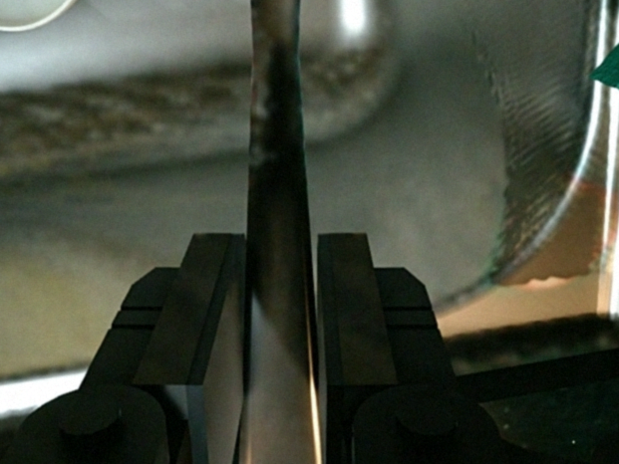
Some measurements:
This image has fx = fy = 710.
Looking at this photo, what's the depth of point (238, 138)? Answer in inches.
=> 16.9
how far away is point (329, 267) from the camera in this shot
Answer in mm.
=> 87
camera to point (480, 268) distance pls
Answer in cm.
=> 28.8
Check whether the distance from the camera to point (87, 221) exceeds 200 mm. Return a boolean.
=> True
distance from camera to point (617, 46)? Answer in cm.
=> 21.4
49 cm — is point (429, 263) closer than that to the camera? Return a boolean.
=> True
